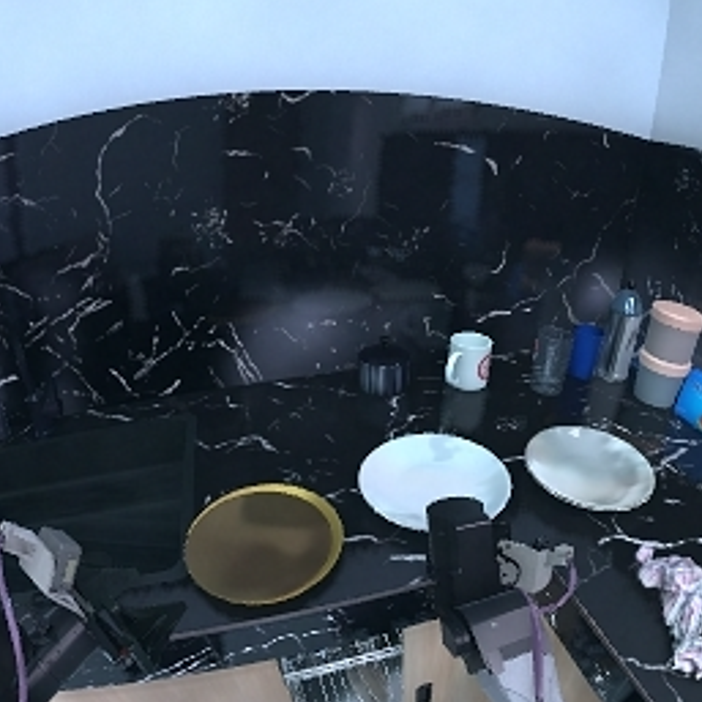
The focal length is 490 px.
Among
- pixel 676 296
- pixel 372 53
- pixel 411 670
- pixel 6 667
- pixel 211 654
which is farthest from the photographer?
pixel 676 296

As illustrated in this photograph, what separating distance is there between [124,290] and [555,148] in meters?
0.958

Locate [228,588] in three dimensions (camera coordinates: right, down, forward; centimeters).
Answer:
(-16.6, 28.2, 54.6)

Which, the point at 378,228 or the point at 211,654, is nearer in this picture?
the point at 211,654

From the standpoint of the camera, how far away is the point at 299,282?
1.003 meters

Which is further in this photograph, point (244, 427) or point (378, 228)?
point (378, 228)

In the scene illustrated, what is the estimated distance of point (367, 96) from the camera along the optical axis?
0.875 meters

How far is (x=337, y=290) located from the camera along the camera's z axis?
102.8cm

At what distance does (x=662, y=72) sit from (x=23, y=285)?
1.513 m

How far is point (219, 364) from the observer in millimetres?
1032

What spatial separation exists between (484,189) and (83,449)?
996 millimetres

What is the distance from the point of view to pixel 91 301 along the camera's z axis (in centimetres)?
91.1

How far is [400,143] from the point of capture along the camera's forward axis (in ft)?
3.039

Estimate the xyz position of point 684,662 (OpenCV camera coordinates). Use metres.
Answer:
(0.371, 0.352, 0.378)

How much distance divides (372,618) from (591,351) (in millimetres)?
786

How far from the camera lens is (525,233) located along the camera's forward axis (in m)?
1.060

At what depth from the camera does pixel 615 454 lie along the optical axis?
2.497 feet
